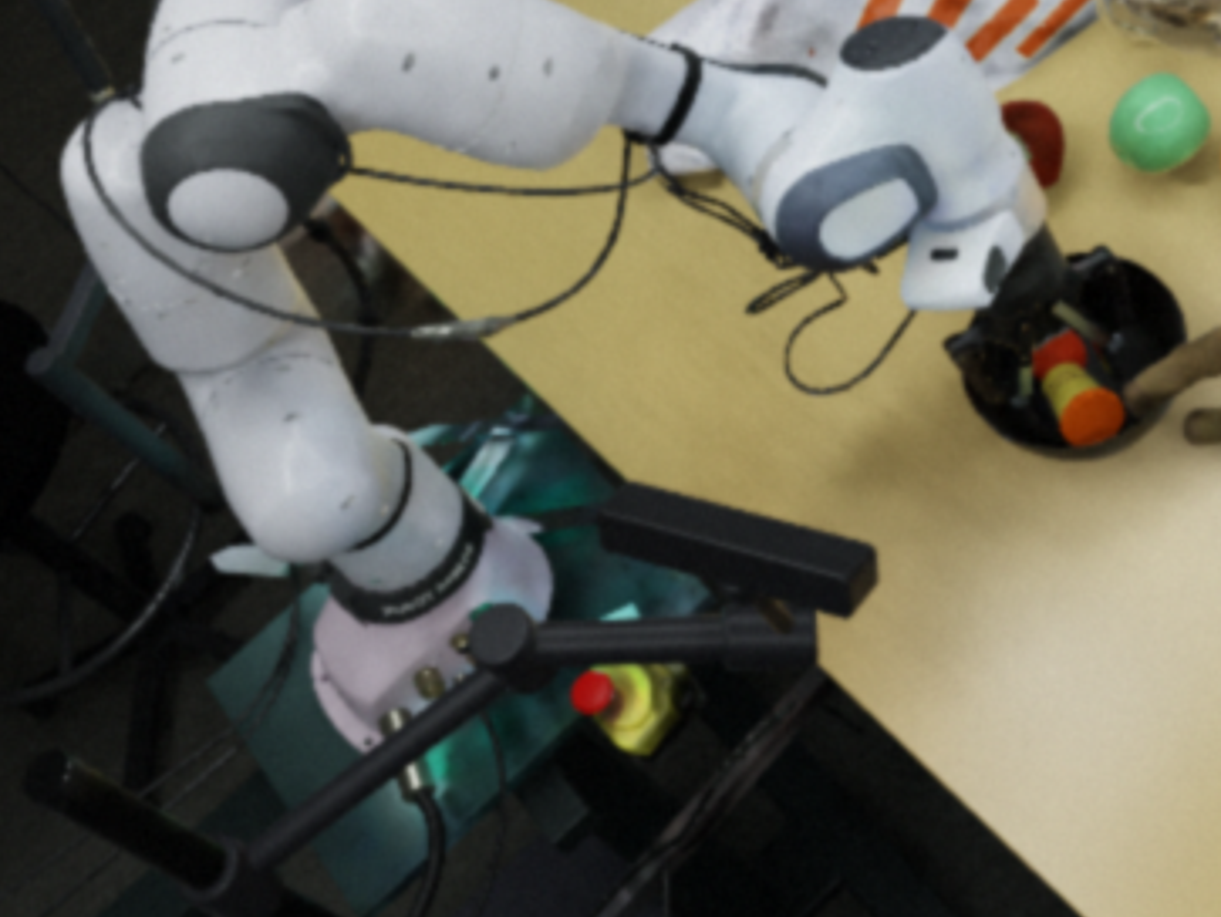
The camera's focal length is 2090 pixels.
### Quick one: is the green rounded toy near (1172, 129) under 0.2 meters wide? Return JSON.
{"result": true}

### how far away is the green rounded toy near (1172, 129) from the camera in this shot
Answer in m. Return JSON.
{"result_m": 1.63}

